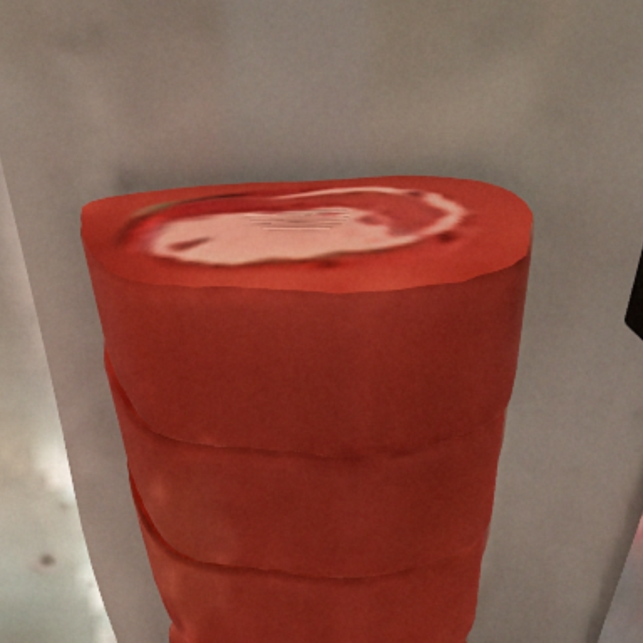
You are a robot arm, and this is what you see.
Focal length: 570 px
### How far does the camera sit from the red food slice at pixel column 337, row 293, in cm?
8.1 centimetres, roughly.

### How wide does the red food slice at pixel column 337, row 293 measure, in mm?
About 72 millimetres.

